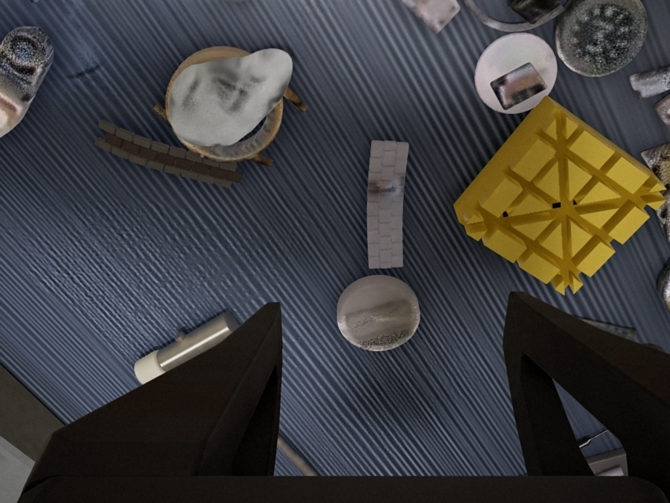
Operator: gripper aperture needed for the yellow holder block?
Robot: 5.3 cm
Operator: gripper aperture needed for the white dial at column 517, row 48?
Robot: 2.7 cm
Operator: Which is farther out, the thin metal bezel or the round grey disc at column 377, row 298?
Robot: the round grey disc
